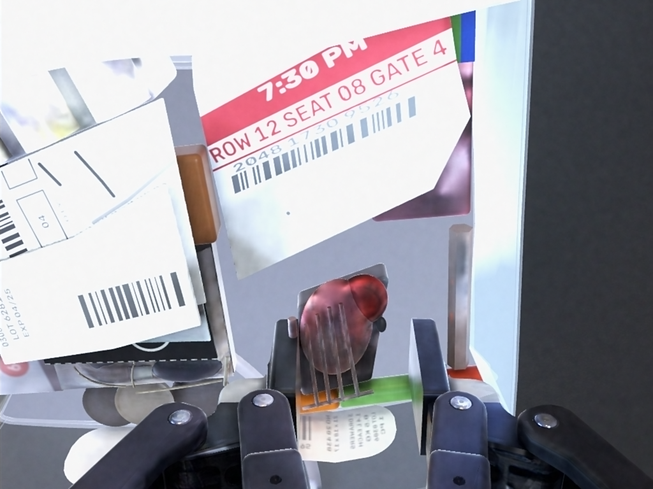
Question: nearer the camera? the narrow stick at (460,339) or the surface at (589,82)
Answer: It's the narrow stick at (460,339).

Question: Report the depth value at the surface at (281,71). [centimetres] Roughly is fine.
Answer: Depth: 16cm.

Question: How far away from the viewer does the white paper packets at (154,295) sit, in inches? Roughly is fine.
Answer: About 7in.

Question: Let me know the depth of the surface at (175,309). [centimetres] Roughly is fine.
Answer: Maybe 17cm.

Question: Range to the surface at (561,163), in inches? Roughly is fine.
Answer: About 12in from the camera.

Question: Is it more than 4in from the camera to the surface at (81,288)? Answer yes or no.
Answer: Yes

